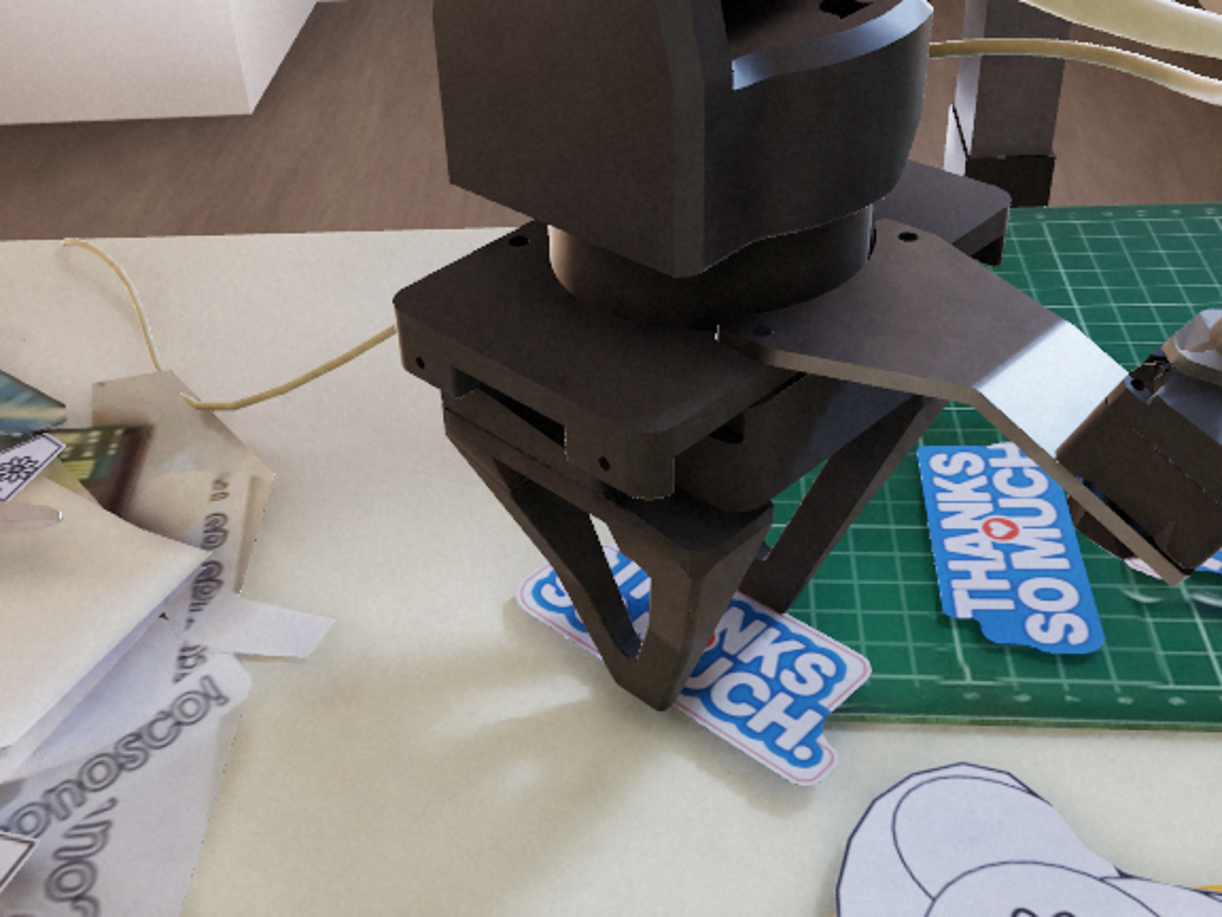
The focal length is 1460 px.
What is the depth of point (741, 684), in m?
0.313
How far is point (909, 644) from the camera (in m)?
0.320
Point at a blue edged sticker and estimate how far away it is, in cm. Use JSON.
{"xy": [1008, 565], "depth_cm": 33.4}
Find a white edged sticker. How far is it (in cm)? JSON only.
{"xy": [754, 695], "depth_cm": 31.0}
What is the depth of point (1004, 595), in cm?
32.7
